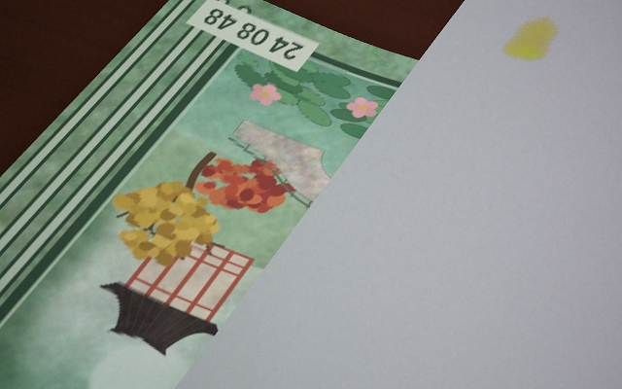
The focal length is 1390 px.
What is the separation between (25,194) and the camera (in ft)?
1.60

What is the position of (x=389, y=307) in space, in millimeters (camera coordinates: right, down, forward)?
(24, 34, 422)

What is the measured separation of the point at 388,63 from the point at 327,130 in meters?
0.05

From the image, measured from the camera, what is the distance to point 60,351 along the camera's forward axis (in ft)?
1.47

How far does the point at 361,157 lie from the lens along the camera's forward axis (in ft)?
1.55

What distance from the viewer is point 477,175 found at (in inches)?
18.15

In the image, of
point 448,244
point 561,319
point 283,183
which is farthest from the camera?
point 283,183

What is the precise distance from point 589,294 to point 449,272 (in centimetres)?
4.3

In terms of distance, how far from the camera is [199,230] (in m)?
0.49

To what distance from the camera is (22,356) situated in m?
0.44

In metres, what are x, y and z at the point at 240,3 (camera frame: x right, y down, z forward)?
(-0.029, -0.078, 0.568)

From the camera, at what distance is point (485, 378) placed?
1.308 ft

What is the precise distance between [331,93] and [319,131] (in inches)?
0.87

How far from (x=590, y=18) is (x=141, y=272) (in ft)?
0.63

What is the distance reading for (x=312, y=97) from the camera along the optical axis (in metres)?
0.54

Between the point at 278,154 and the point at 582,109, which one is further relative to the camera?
the point at 278,154

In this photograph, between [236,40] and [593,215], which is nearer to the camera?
[593,215]

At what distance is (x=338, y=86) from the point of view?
0.54 meters

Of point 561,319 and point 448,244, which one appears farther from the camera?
point 448,244

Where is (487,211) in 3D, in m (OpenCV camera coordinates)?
(0.057, 0.005, 0.448)

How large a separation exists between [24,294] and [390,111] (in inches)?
5.56

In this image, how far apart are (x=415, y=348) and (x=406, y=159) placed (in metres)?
0.08

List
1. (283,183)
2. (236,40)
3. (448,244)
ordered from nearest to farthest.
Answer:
(448,244) → (283,183) → (236,40)
